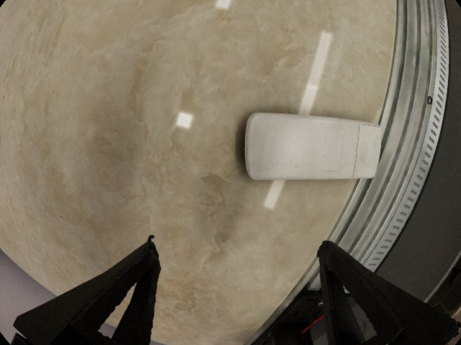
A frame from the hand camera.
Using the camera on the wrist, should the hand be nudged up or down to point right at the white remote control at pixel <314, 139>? up
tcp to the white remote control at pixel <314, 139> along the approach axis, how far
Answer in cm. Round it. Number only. 8
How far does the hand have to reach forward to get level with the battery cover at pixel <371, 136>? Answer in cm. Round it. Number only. 8
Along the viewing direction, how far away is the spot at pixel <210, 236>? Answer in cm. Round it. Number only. 19
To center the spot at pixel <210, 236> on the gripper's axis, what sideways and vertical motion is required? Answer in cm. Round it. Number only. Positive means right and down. (-3, 7)
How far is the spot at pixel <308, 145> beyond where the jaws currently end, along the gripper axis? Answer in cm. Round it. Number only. 8
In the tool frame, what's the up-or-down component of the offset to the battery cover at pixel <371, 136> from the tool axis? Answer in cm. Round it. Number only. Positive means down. -4
